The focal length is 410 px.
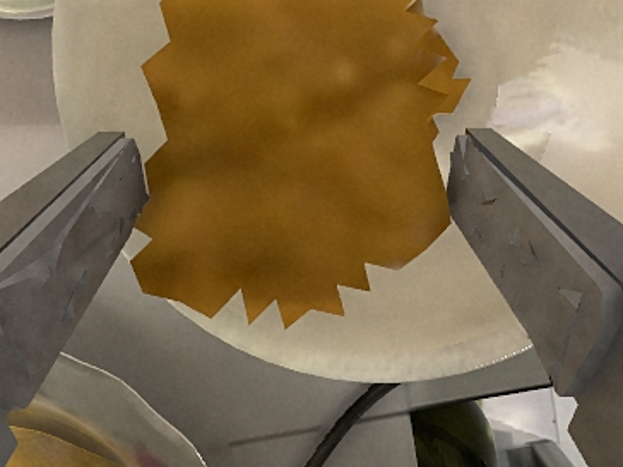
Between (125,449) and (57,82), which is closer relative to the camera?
(57,82)

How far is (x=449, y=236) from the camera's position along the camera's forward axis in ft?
0.446

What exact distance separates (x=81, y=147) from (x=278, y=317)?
66 mm

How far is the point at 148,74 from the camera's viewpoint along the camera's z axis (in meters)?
0.065

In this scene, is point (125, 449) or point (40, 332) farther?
point (125, 449)

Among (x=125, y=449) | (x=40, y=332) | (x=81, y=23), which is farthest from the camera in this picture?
(x=125, y=449)

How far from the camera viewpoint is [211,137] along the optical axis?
7.1 cm

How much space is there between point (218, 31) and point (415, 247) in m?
0.051

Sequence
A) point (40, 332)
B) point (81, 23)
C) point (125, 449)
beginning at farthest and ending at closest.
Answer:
point (125, 449)
point (81, 23)
point (40, 332)

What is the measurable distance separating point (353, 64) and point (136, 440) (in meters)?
0.139

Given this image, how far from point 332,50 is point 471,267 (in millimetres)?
85

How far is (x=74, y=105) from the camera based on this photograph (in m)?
0.092

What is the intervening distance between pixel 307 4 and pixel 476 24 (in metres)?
0.096

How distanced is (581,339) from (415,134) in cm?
4.0

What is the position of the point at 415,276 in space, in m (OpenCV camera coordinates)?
(0.032, 0.010, 0.130)

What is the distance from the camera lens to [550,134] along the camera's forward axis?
0.411 feet

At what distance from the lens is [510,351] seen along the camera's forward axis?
10.8 centimetres

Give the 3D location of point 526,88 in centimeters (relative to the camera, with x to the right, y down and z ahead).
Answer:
(7.2, -5.0, 12.9)

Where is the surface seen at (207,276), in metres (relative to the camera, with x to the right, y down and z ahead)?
(-0.018, 0.006, 0.075)

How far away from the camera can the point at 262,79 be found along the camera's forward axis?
0.066m

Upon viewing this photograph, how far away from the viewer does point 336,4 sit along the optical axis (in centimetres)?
6.4

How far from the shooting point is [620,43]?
104mm
